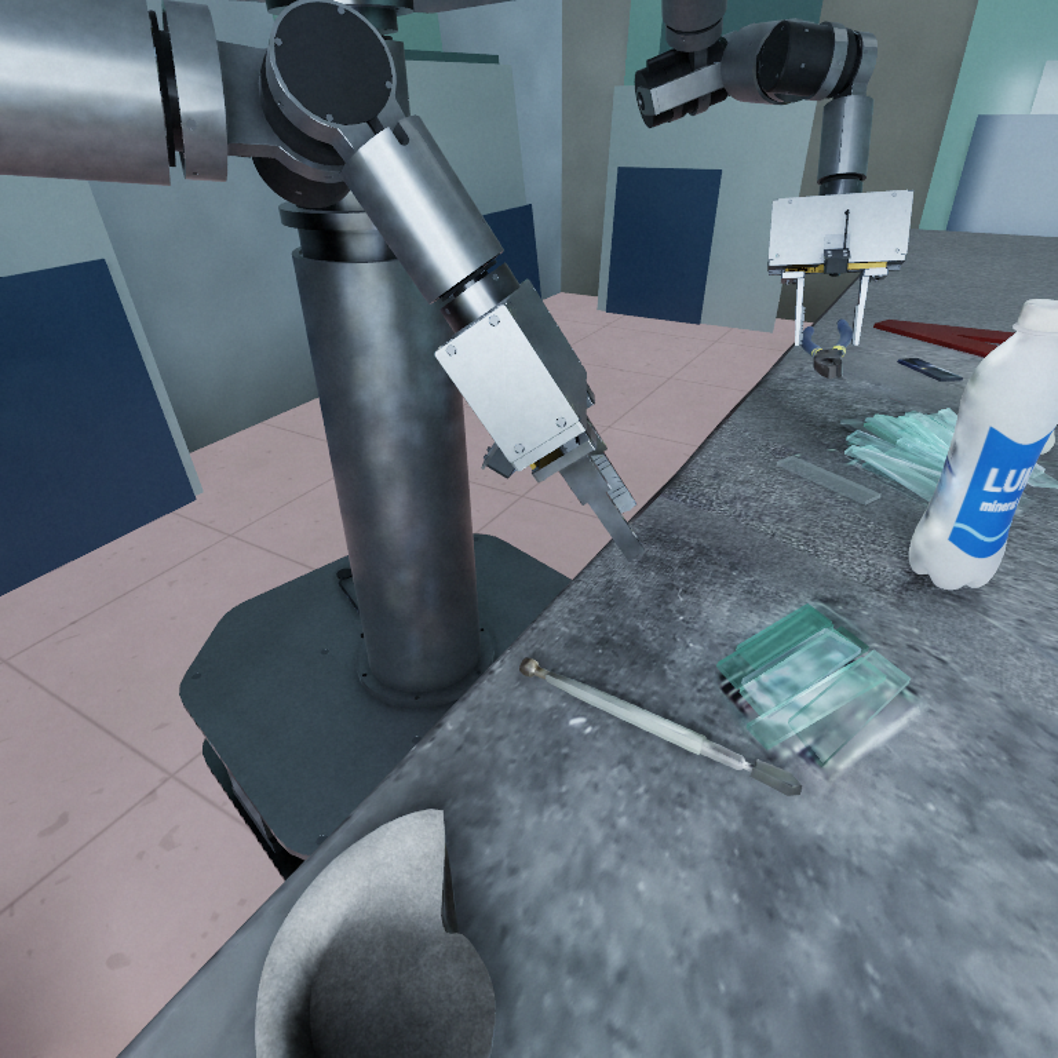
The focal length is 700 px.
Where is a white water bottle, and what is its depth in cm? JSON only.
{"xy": [998, 458], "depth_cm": 48.2}
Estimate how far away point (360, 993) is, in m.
0.293
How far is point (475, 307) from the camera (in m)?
0.377
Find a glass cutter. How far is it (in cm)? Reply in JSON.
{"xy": [576, 688], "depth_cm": 45.0}
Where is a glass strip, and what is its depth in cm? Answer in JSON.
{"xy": [768, 683], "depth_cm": 44.5}
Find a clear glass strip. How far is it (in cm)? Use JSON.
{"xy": [805, 471], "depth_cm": 71.0}
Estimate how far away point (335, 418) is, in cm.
73.4
